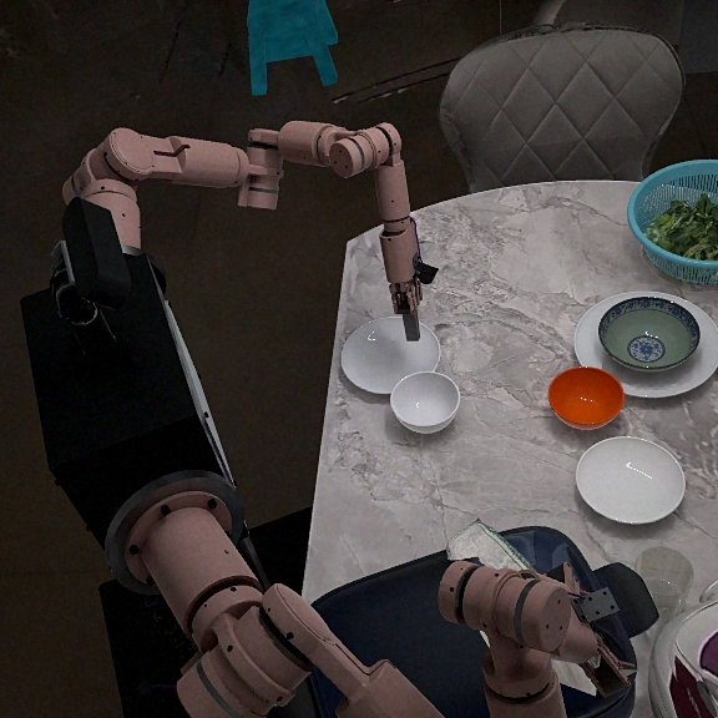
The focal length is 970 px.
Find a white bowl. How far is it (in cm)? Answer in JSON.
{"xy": [424, 398], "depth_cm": 166.0}
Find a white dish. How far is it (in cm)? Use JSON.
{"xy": [653, 481], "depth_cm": 147.2}
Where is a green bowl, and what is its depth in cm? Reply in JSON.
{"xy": [660, 340], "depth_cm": 162.3}
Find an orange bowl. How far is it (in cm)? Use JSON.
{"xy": [598, 393], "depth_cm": 158.3}
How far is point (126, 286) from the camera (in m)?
1.029
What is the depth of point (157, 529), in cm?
106.2
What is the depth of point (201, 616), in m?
0.972
